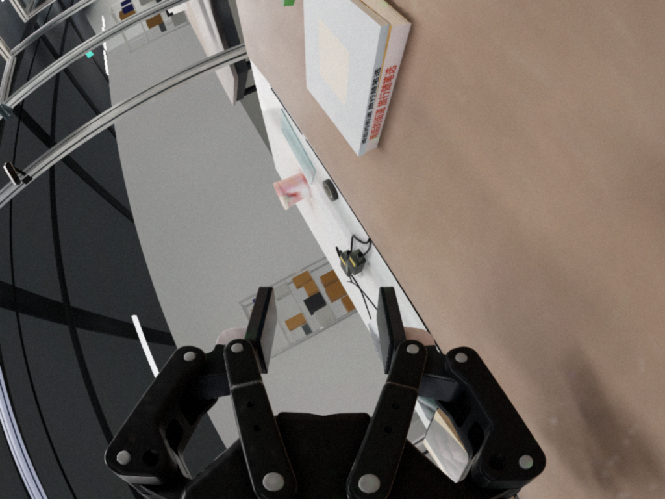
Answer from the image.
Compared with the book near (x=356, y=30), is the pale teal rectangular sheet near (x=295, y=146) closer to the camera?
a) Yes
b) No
b)
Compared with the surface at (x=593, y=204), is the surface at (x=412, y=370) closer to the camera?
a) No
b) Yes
b)
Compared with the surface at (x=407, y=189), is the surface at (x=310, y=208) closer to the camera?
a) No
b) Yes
a)
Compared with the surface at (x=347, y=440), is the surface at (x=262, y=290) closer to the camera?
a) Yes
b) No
b)
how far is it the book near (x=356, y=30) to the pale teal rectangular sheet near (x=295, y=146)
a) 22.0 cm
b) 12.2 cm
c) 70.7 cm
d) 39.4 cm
c)
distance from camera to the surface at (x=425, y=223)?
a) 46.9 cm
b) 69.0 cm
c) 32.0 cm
a)
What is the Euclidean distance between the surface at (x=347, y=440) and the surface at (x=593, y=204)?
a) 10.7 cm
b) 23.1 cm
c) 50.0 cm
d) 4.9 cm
b)
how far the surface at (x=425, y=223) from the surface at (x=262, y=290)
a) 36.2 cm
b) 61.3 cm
a)
